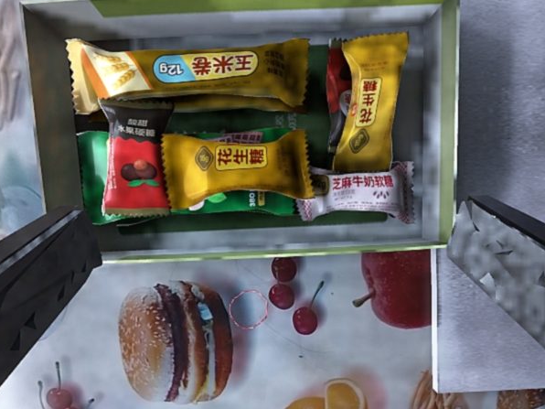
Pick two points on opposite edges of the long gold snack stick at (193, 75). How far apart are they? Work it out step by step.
Actual size ≈ 14.0 cm
Opposite edges: (72, 76), (307, 75)
Apparent size = sqrt((307 - 72)^2 + (76 - 75)^2) = 235 px
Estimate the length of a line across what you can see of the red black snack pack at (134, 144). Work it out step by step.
Actual size ≈ 6.6 cm
Opposite edges: (131, 214), (136, 100)
Apparent size = sqrt((136 - 131)^2 + (214 - 100)^2) = 114 px
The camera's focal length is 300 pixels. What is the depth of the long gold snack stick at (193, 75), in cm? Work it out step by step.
Distance = focal length * actual size / apparent size = 300 * 14.0 / 235 = 17.9 cm
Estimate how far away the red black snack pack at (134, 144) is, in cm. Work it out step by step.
Distance = focal length * actual size / apparent size = 300 * 6.6 / 114 = 17.4 cm
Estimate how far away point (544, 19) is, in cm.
20.4
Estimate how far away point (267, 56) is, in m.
0.168
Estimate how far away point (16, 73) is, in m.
0.210
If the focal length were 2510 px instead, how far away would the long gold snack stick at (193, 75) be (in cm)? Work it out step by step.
Distance = focal length * actual size / apparent size = 2510 * 14.0 / 235 = 149.5 cm
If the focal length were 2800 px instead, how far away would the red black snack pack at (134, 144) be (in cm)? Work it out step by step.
Distance = focal length * actual size / apparent size = 2800 * 6.6 / 114 = 162.1 cm
